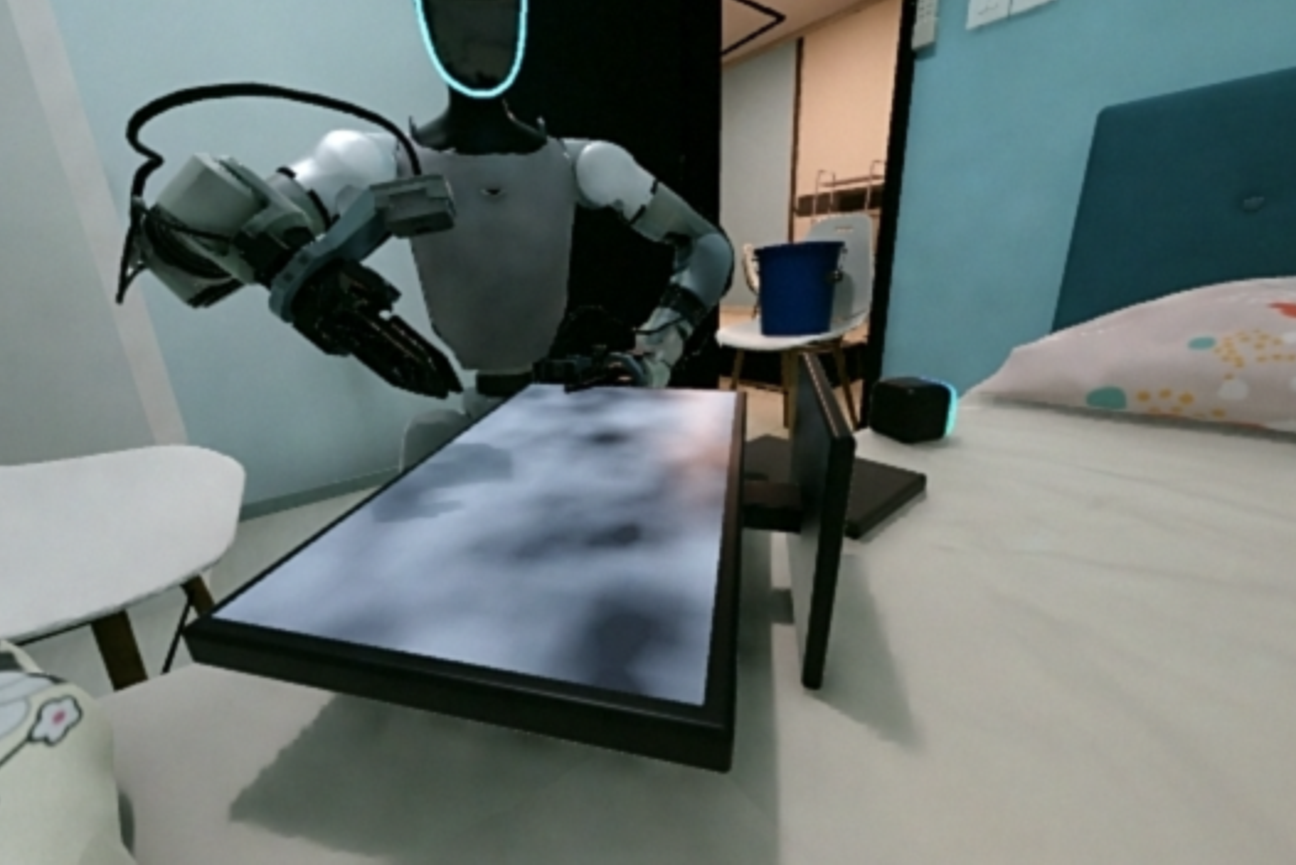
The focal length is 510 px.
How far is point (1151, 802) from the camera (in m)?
0.231
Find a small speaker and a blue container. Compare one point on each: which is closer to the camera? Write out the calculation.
Small speaker: pixel (922, 422), depth ≈ 64.1 cm
Blue container: pixel (801, 267), depth ≈ 162.2 cm
Compare the depths: 64.1 < 162.2
Closer: small speaker
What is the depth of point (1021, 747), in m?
0.259
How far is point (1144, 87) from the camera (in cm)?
103.6
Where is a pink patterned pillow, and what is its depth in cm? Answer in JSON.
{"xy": [1208, 358], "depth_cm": 63.8}
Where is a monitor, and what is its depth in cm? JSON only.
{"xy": [565, 526], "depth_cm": 30.2}
